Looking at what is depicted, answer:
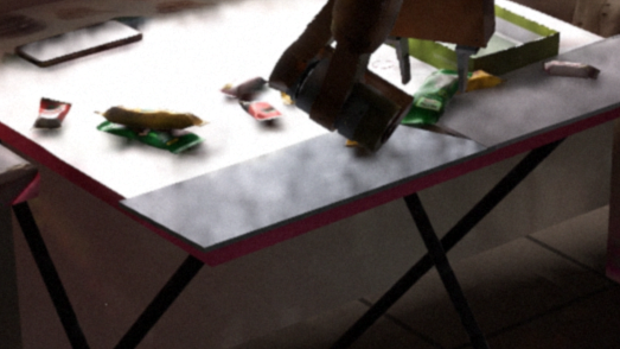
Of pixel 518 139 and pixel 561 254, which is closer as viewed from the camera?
pixel 518 139

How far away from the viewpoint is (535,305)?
3.624 meters

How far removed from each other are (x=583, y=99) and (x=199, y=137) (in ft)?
1.630

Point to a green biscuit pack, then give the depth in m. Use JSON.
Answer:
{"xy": [180, 139], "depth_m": 2.511}

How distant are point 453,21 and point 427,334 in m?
1.123

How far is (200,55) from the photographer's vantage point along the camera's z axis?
109.60 inches

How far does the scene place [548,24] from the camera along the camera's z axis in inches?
113.08

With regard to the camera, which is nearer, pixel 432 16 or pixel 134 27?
pixel 432 16

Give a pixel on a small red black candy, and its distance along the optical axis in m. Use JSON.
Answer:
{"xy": [49, 115], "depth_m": 2.566}

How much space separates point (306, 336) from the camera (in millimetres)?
3537

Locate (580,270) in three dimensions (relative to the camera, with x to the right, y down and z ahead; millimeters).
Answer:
(495, 175, 3744)

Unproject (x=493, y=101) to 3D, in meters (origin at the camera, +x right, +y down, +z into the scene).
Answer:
(0.234, -0.093, 2.608)

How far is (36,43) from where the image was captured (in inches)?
110.62

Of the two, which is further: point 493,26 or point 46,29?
point 46,29

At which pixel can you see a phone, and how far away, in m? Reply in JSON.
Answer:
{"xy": [116, 31], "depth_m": 2.844}

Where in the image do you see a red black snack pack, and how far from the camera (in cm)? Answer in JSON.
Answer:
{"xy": [255, 110], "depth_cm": 257.8}

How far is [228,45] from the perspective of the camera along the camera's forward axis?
2.815 metres

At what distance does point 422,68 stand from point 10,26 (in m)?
0.602

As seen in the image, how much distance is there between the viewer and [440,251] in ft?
10.061

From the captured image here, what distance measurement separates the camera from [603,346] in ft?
11.455

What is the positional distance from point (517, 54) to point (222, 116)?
409mm
